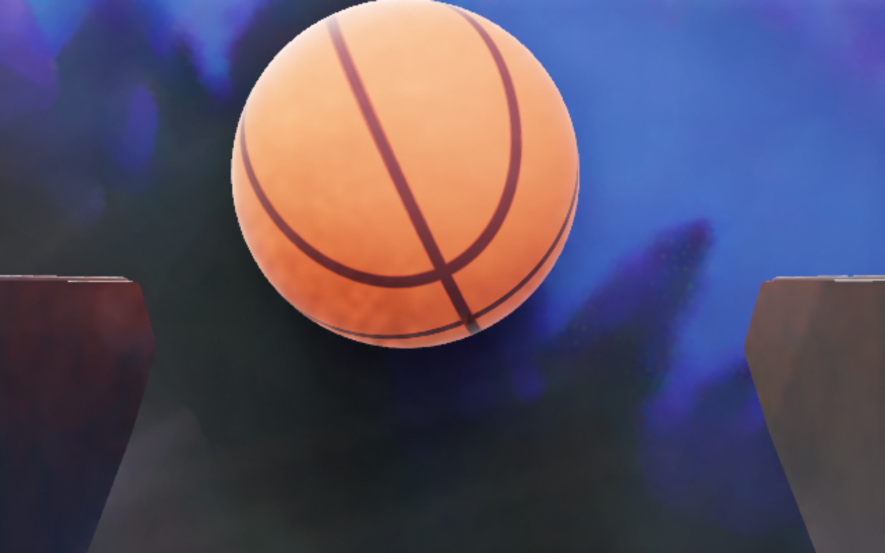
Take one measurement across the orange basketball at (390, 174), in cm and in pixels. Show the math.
Actual span: about 5.7 cm
Edges: (232, 174), (579, 174)
Span in pixels = 579 - 232 = 347 px
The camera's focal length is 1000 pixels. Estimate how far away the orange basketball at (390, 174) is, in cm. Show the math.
Distance from the camera = focal length * actual span / span in pixels = 1000 * 5.7 / 347 = 16.4 cm
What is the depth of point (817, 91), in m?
0.21
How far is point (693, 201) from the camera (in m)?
0.21
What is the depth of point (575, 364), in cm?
21.0
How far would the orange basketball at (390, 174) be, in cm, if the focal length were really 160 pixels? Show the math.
Distance from the camera = focal length * actual span / span in pixels = 160 * 5.7 / 347 = 2.6 cm
